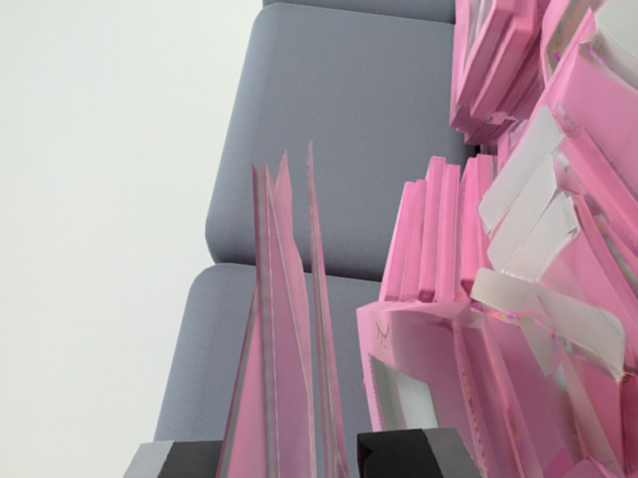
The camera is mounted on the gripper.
[request] Looking at this photo, is pixel <404, 16> farther from the camera than the leaning pink box at <429, 258>? Return a boolean.
[reply] true
[request] Give the depth of pixel <543, 208> relative to the camera. Give it in millimetres.
[reply] 390 mm
[request] closer to camera: pixel <433, 182> or pixel <452, 158>?
[reply] pixel <433, 182>
[request] For this image, is the camera closer to pixel <481, 373> or not, when compared with pixel <393, 365>? Return a boolean.
[reply] true
